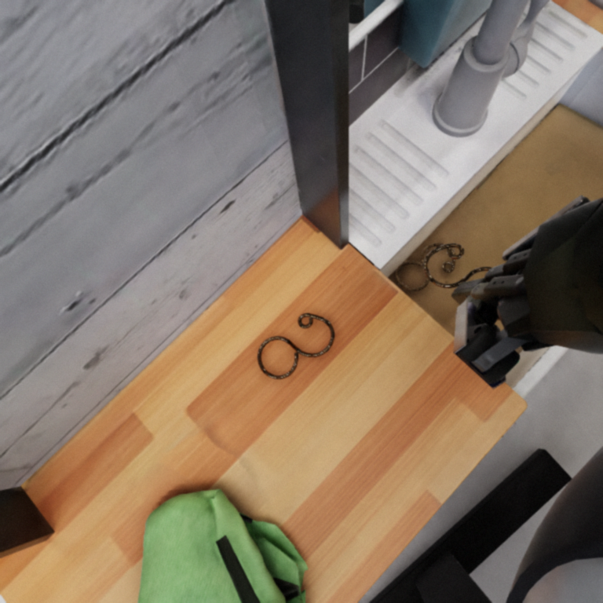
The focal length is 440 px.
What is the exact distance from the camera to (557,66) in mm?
422

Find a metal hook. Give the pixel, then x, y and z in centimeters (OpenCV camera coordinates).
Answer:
(427, 257), at (10.3, -3.6, 35.9)

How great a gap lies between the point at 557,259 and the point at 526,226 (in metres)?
0.32

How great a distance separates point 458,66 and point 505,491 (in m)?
0.76

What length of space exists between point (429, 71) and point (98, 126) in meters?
0.36

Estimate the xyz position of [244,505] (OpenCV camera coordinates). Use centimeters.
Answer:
(-4.5, 16.0, 34.7)

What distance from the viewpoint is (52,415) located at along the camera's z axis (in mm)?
319

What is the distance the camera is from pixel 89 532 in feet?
1.15

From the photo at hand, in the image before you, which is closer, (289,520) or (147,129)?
(147,129)

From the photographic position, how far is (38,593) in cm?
34.1

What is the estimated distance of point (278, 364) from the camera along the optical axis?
371mm

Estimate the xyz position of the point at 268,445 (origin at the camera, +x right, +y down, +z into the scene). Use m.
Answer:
(-0.026, 0.117, 0.356)

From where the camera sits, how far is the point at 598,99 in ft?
1.57

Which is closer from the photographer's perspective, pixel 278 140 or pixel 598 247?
pixel 598 247

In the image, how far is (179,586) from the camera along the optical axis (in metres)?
0.31

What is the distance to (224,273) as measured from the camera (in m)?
0.36

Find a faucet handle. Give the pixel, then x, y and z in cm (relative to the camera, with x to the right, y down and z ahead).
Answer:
[521,33], at (17.9, -21.8, 35.9)

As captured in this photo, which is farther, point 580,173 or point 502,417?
point 580,173

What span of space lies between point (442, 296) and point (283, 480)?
10.09 inches
